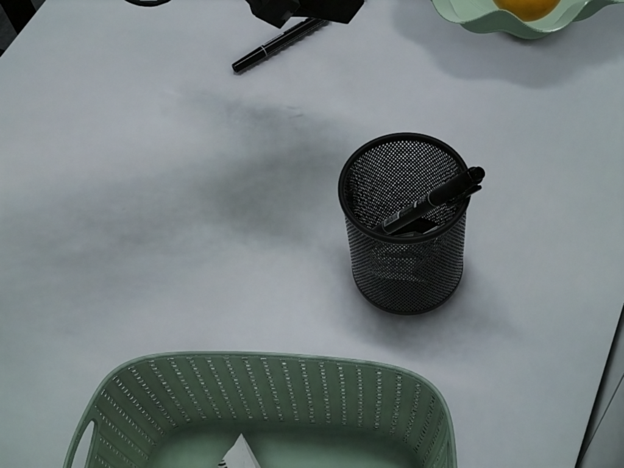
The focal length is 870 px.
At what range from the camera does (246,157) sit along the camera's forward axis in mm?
699

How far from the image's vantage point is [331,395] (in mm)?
535

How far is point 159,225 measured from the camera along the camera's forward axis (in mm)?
673

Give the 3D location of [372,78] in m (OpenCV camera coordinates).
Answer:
(0.051, -0.130, 0.728)

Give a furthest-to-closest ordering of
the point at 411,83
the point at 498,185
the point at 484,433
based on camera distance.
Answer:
the point at 411,83 > the point at 498,185 > the point at 484,433

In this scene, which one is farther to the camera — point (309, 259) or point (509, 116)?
point (509, 116)

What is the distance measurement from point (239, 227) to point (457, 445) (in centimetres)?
23.1

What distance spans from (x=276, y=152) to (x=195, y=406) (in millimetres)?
228

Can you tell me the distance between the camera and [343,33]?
759 mm

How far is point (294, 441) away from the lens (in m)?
0.568

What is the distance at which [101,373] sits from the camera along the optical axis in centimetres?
61.2

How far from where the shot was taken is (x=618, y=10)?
0.738m

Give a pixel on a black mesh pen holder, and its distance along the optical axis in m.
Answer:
(432, 294), 0.590 m

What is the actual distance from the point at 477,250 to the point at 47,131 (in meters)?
0.374

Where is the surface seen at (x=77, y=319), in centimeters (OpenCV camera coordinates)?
(-17.2, 6.2, 63.8)

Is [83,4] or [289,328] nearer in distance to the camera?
[289,328]

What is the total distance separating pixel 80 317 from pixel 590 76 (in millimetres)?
443

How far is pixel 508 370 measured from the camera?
580 millimetres

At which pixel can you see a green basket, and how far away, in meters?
(187,438), 0.577 meters
